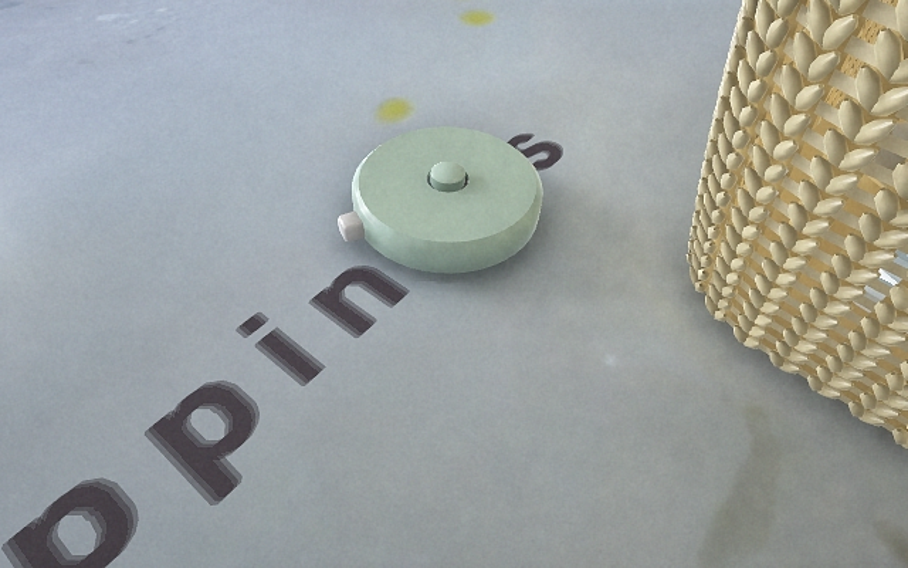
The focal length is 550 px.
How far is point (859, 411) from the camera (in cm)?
11.1
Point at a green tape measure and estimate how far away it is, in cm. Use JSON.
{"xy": [464, 220], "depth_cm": 13.5}
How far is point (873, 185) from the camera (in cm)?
16.5
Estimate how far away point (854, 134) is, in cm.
7.7
